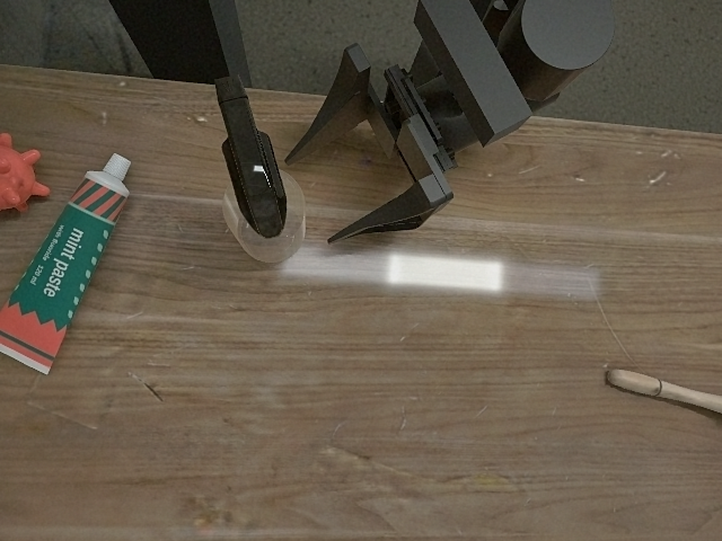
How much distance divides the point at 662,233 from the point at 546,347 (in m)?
0.17

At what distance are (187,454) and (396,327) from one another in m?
0.21

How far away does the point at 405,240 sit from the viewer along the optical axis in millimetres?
476

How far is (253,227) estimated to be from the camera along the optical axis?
11.93 inches

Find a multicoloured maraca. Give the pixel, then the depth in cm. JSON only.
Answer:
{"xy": [690, 396], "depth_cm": 46.4}

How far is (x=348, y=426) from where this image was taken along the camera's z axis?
0.45 meters

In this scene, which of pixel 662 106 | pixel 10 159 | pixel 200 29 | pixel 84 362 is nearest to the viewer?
pixel 10 159

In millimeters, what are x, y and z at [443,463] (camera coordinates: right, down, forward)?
(74, 172, 454)

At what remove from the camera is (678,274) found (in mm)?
502

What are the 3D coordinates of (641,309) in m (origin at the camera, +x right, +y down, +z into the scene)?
(0.271, 0.038, 0.493)

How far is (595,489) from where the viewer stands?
0.47 m

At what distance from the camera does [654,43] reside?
1.54 m

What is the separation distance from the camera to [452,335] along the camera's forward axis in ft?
1.54

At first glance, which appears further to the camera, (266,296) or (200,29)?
(200,29)

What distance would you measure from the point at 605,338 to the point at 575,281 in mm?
61

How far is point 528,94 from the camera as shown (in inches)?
13.47

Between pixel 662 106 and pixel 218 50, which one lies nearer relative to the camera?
pixel 218 50

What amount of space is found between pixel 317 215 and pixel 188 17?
0.47m
